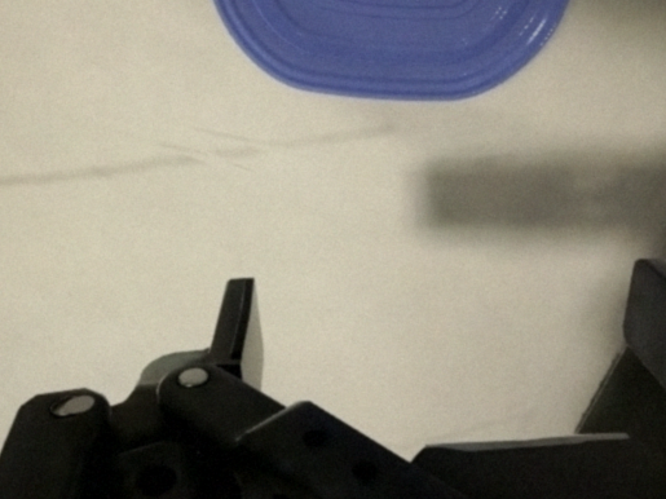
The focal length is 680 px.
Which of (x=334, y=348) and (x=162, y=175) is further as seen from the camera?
(x=334, y=348)

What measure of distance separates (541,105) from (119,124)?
15.5 cm

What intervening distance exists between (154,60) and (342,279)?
116mm

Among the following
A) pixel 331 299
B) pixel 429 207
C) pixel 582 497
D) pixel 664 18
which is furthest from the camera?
pixel 331 299

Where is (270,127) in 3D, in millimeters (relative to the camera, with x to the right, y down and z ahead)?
(-23, -45, 250)

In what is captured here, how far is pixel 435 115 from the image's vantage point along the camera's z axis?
0.250 meters

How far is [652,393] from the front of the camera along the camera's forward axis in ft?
0.886

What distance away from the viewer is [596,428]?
0.307m

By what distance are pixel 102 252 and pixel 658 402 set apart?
0.231m

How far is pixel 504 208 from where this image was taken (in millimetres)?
274

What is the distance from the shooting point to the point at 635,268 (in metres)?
0.154

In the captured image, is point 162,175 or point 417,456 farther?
point 162,175

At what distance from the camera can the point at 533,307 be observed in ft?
0.995

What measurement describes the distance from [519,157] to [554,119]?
0.061 feet

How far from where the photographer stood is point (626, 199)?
274 mm

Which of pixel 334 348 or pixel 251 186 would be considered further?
pixel 334 348

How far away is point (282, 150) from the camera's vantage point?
256mm

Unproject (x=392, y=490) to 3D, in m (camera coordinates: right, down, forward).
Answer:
(0.007, 0.028, 0.078)

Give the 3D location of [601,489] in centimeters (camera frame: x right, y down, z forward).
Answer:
(3.5, 3.1, 8.7)

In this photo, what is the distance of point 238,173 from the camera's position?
0.260 metres

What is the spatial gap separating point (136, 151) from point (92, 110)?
0.069 feet

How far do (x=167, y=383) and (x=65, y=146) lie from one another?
171 mm

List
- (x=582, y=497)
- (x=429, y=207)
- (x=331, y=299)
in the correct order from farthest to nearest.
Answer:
(x=331, y=299) > (x=429, y=207) > (x=582, y=497)
